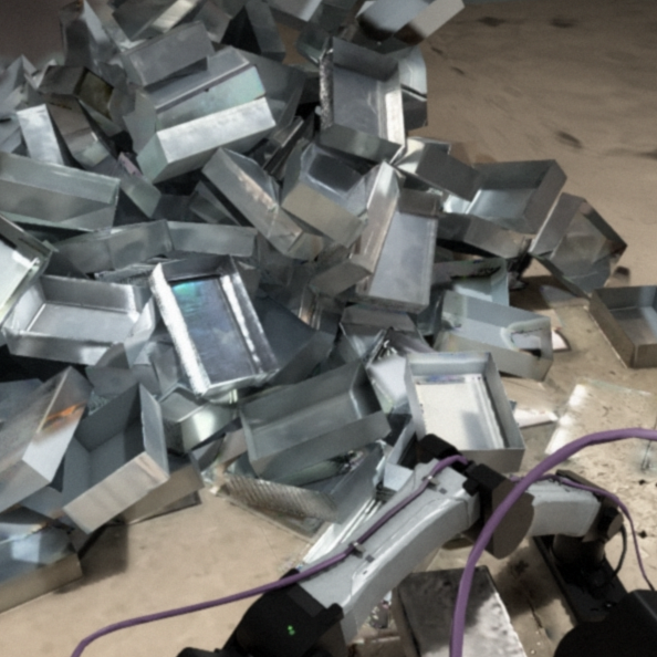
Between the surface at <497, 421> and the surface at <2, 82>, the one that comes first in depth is the surface at <497, 421>.
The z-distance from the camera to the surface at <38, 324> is 1.29 m.
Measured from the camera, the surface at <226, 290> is 1.33 m away.
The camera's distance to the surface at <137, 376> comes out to 1.21 m.
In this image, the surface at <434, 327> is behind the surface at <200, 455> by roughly 0.28 m.
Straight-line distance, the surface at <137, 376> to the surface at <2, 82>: 0.80 m.
